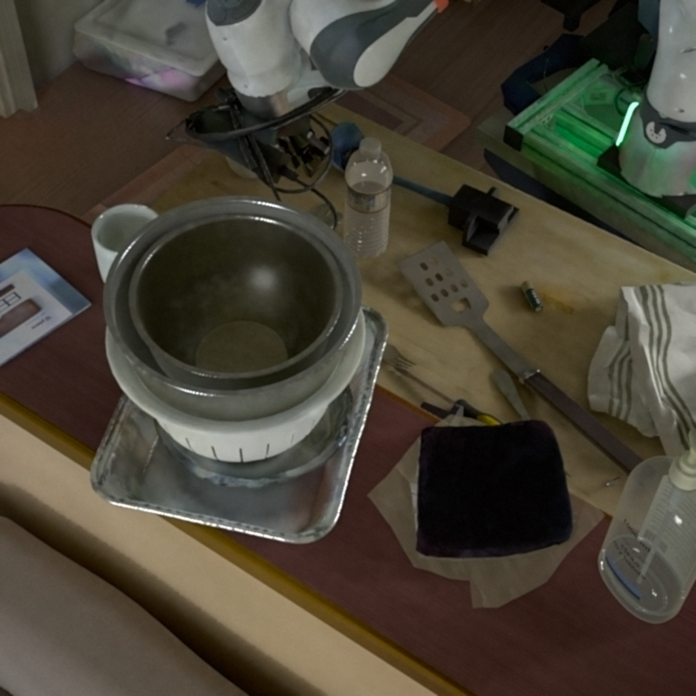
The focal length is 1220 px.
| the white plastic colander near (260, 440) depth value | 1.2 metres |
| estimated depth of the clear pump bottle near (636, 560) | 1.2 metres |
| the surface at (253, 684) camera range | 1.8 metres |
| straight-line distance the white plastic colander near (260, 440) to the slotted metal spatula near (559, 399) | 0.5 metres |
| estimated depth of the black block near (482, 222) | 1.8 metres |
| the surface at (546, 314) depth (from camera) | 1.7 metres |
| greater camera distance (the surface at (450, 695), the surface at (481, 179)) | the surface at (481, 179) |
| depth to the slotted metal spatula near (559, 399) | 1.6 metres |
